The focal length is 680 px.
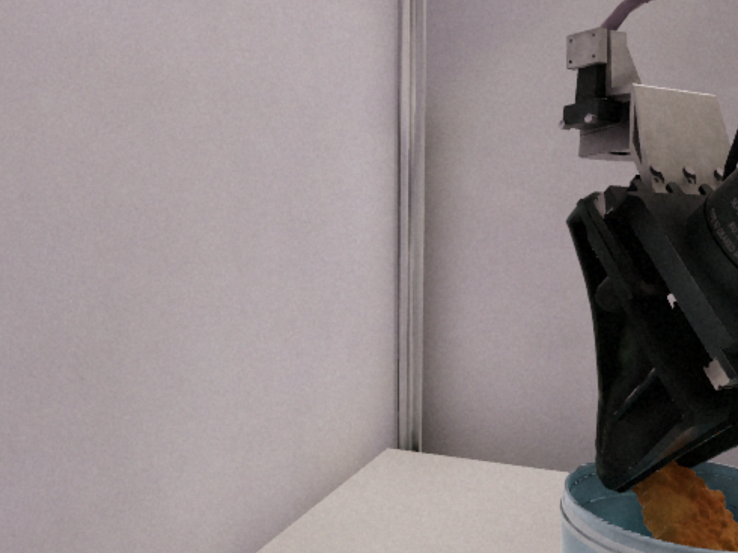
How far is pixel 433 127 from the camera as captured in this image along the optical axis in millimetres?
868

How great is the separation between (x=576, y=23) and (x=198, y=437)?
2.029 ft

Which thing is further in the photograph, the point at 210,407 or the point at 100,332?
the point at 210,407

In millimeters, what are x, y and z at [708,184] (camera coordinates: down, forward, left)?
(-39, 288, -144)

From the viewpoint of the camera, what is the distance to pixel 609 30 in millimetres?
297

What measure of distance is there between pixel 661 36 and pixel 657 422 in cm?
62.0

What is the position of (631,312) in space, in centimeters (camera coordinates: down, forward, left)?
(1.4, 25.6, -10.0)

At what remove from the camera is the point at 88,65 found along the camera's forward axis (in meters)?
0.42

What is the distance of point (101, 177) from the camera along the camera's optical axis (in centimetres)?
43.1

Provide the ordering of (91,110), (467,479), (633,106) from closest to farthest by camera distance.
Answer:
1. (633,106)
2. (91,110)
3. (467,479)

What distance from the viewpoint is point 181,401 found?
50.4cm

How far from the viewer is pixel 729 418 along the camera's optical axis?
24.5cm

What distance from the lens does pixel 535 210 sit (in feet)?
2.70

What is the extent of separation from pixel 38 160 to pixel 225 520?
32.3 cm

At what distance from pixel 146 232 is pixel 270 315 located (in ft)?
0.56

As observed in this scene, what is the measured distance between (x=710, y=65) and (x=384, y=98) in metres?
0.36

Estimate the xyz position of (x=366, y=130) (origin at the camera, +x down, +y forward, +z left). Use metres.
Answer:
(-0.170, 0.798, 0.002)

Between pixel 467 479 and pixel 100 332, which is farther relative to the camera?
pixel 467 479

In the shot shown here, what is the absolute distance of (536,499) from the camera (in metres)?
0.67

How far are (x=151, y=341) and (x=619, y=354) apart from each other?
0.32 m

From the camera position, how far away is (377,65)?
82.1 centimetres

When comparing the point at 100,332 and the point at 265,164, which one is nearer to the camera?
the point at 100,332

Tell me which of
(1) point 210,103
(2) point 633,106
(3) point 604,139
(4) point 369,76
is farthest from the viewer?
(4) point 369,76
